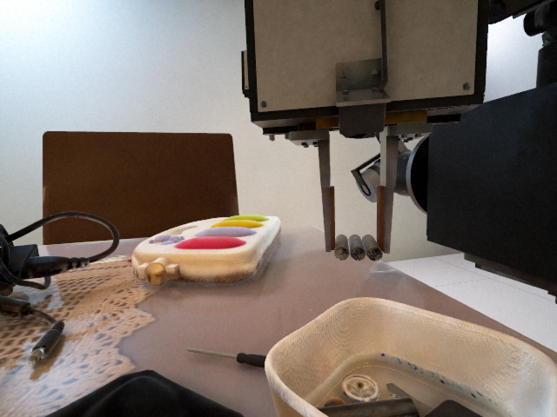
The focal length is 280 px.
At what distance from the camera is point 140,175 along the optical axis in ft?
2.319

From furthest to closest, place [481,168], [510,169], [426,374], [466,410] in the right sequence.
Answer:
[481,168]
[510,169]
[426,374]
[466,410]

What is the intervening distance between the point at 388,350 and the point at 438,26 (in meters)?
0.184

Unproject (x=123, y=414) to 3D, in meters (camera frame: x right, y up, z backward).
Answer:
(-0.059, -0.079, -0.108)

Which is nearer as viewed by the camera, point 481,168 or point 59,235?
point 481,168

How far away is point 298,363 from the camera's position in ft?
0.405

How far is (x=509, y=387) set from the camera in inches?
4.45

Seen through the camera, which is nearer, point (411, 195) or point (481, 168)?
point (481, 168)

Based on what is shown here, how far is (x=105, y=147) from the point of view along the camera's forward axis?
2.261ft

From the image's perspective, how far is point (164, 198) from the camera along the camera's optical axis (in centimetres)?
71.8

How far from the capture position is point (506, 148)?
41.7 centimetres

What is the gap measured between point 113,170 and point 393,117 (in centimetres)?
69.6

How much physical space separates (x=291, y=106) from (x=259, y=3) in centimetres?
6.8

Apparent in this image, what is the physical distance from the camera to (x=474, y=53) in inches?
6.39

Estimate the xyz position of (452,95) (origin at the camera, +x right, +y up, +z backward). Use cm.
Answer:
(10.3, 6.7, -16.7)

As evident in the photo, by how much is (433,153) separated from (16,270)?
652 millimetres

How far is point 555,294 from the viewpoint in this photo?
1.264ft

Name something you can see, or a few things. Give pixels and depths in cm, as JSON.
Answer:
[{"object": "black power adapter", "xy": [42, 267], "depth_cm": 28.0}, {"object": "small black screwdriver", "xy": [258, 362], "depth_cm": 16.4}, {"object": "cream toy", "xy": [235, 261], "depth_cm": 29.0}, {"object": "small bobbin", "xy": [357, 385], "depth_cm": 13.4}]
